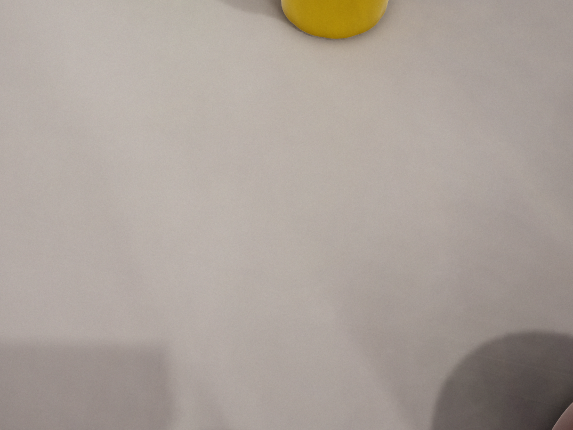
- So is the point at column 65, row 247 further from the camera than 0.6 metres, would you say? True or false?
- False
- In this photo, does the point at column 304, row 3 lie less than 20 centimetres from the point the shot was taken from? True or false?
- False
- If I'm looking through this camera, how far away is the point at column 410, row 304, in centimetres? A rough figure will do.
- Its depth is about 25 centimetres.
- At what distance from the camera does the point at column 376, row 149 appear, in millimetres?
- Estimated at 282 millimetres.
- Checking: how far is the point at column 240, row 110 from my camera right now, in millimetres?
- It's about 292 millimetres away.
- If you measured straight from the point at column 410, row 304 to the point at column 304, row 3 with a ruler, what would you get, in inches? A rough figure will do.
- roughly 5 inches
